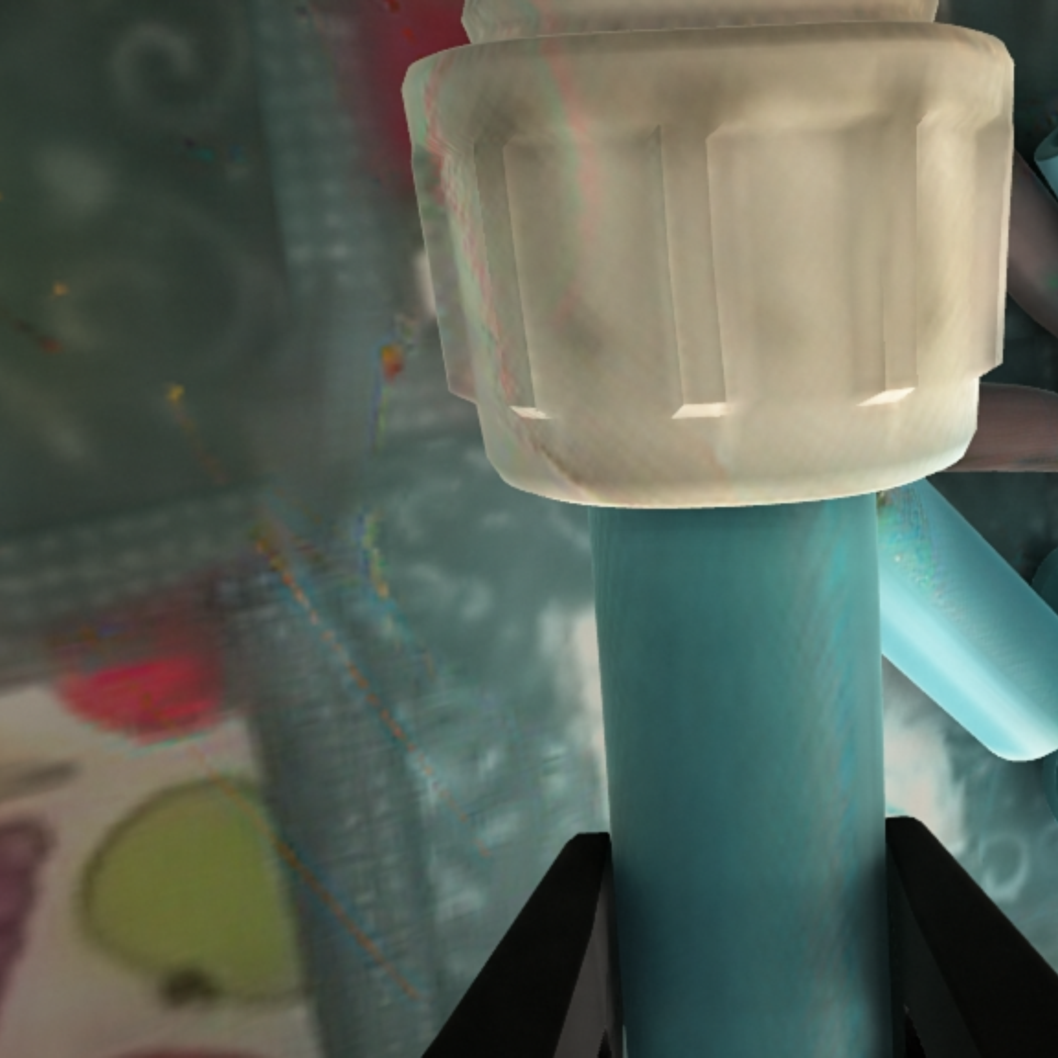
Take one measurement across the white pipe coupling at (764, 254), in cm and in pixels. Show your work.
Actual size ≈ 3.8 cm
Edge pixels: (426, 254), (1006, 254)
Size in the image = 1006 − 426 = 580 px
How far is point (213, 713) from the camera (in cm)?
14.1
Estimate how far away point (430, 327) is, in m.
0.151
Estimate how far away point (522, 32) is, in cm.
8.1
